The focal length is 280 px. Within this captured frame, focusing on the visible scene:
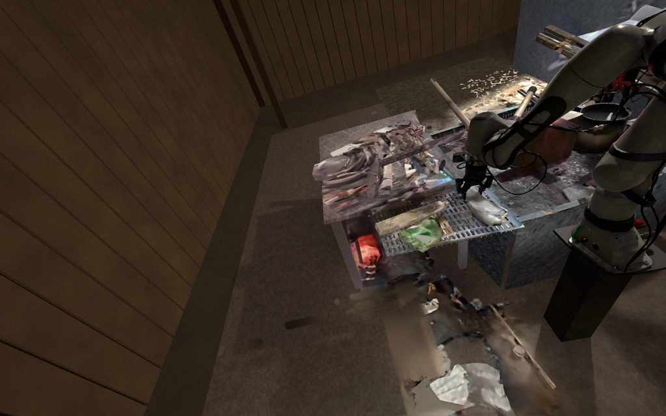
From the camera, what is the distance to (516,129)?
2.641 ft

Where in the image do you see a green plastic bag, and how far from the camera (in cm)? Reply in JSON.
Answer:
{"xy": [427, 230], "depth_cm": 112.3}

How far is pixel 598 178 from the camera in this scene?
2.626ft

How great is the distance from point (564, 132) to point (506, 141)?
0.968 metres

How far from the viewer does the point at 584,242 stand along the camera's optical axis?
0.993 m

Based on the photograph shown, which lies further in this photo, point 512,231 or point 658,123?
point 512,231

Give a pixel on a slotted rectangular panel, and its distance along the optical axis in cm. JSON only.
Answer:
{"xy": [452, 225], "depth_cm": 114.4}

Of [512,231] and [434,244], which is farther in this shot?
[512,231]

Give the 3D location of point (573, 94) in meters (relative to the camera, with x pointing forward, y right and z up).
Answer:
(0.712, 0.610, 0.288)

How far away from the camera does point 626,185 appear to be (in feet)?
2.488

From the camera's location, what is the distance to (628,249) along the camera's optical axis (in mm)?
889

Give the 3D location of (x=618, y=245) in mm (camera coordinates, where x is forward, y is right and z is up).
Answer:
(898, 914, -120)

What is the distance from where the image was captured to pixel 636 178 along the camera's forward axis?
743mm

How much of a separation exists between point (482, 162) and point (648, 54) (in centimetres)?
46.1

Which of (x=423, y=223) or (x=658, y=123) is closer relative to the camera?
(x=658, y=123)

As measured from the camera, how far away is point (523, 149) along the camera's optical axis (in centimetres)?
89.2

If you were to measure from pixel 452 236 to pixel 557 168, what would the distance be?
90.1 cm

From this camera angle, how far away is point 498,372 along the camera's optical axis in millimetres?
1281

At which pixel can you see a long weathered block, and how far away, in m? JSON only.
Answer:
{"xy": [402, 218], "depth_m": 1.192}

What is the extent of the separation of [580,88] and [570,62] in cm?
7.3
